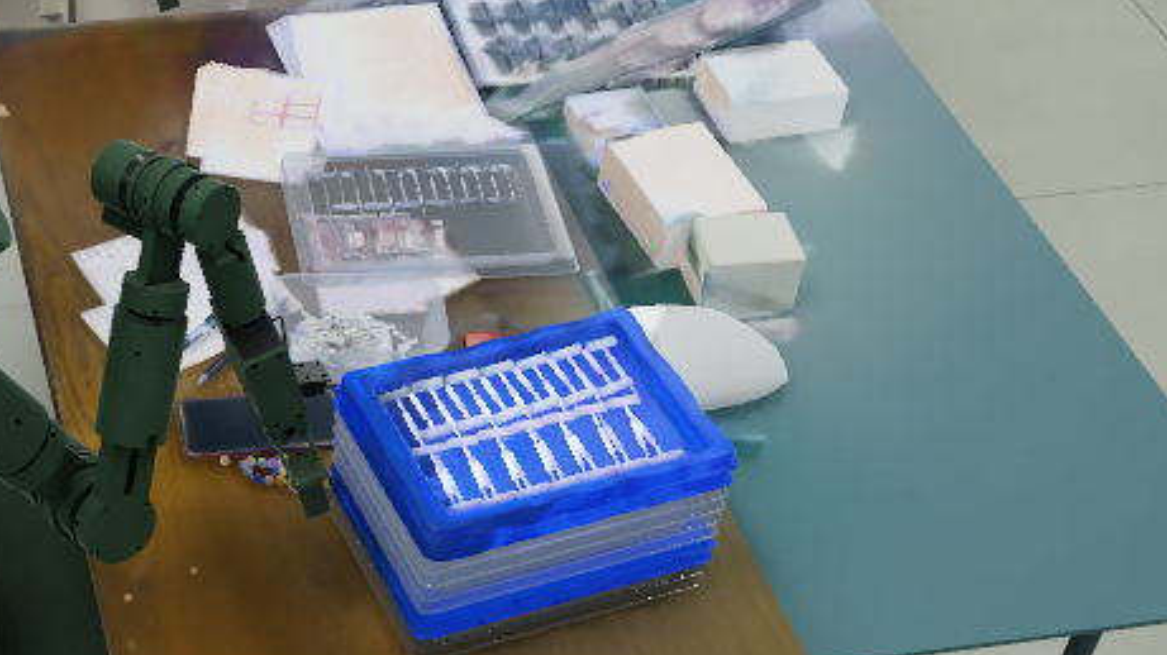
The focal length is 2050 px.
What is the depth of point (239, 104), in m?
2.48
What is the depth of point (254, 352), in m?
1.72
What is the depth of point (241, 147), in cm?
242.3
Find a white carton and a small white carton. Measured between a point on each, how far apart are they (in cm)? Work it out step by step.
White carton: at (682, 158), depth ≈ 238.5 cm
Small white carton: at (765, 254), depth ≈ 226.7 cm
Gap in the image plane ≈ 15.4 cm
Depth gap = 238.5 − 226.7 = 11.8 cm
Straight-line distance = √(gap in the image plane² + depth gap²) = √(15.4² + 11.8²) = 19.4 cm
